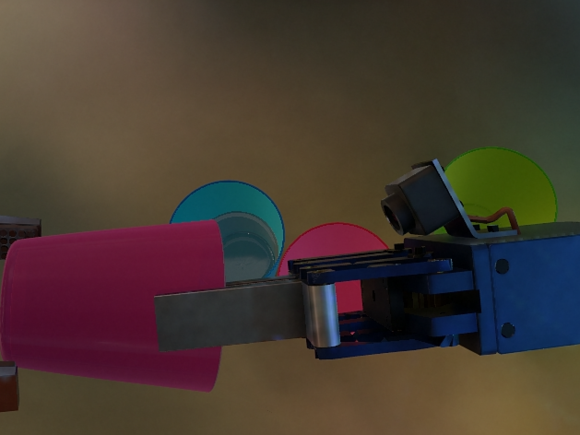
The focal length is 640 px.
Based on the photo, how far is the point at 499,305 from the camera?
229 mm

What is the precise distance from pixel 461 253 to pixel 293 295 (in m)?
0.065

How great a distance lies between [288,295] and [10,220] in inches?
5.50

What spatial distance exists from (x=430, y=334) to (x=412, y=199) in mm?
55

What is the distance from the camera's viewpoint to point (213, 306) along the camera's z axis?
0.807ft

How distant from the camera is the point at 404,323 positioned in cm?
24.3

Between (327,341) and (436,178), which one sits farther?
(436,178)

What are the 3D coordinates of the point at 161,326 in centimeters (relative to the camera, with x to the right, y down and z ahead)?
(-4.9, 4.2, 24.5)

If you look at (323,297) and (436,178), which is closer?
(323,297)

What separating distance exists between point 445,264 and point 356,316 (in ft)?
0.237

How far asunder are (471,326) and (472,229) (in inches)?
1.73

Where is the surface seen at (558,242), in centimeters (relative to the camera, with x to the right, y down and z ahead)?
(9.7, 0.9, 23.2)

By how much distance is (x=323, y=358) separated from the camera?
0.752 ft

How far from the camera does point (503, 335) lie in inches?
9.06

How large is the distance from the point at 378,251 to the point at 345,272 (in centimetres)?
7.0

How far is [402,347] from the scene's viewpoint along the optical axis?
23.1cm

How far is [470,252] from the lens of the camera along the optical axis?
0.229 metres

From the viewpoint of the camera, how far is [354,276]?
229 millimetres

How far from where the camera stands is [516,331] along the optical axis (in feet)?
0.755

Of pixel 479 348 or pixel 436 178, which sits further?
pixel 436 178

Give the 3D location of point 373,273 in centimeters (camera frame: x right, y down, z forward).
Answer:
(3.0, 2.0, 23.0)
